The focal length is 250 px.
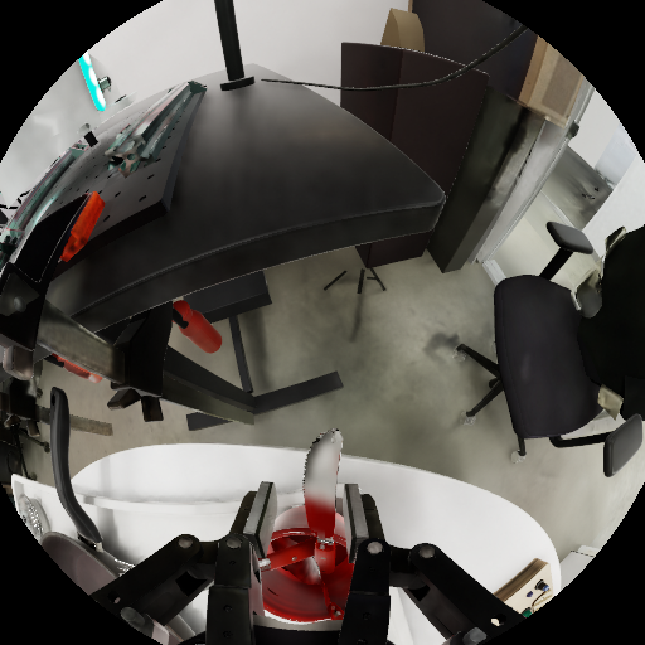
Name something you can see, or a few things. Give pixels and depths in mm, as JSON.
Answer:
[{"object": "office chair", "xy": [588, 330], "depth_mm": 482}, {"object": "knife", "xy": [316, 474], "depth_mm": 90}]

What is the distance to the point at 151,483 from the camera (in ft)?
0.624

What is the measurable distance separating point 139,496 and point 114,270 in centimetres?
27.3

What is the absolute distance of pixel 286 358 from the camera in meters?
1.009

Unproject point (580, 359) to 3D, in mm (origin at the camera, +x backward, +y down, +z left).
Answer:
(-497, 124, -859)

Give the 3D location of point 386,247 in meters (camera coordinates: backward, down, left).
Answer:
(-1.069, -0.342, -0.290)

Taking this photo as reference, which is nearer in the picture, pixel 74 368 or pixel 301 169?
pixel 301 169

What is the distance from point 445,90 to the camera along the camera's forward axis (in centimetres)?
42.4

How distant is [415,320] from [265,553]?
110.1 centimetres

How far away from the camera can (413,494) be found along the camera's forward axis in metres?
0.191

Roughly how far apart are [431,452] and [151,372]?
39.78 inches

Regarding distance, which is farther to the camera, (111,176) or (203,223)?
(111,176)

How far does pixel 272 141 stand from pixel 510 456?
1321mm

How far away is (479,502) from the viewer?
7.05 inches

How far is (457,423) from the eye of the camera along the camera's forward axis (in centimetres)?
87.0

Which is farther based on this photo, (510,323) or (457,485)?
(510,323)

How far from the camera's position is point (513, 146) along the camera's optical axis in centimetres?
49.2

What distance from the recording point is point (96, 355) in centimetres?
8.6
